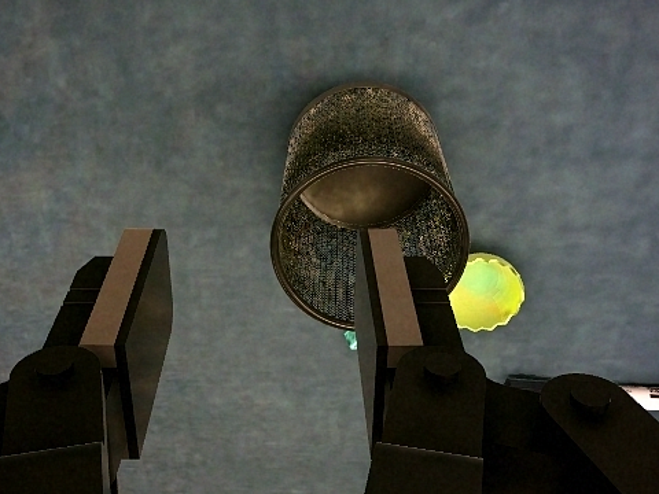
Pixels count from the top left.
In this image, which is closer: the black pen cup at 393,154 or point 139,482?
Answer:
Pretty sure it's the black pen cup at 393,154.
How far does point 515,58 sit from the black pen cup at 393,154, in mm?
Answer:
They're about 111 mm apart.
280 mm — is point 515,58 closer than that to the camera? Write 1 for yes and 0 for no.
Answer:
0
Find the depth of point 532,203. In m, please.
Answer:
Looks like 0.485 m.
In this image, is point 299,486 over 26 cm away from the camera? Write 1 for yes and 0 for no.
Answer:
1
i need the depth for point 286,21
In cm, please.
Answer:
Roughly 42.9 cm from the viewpoint.
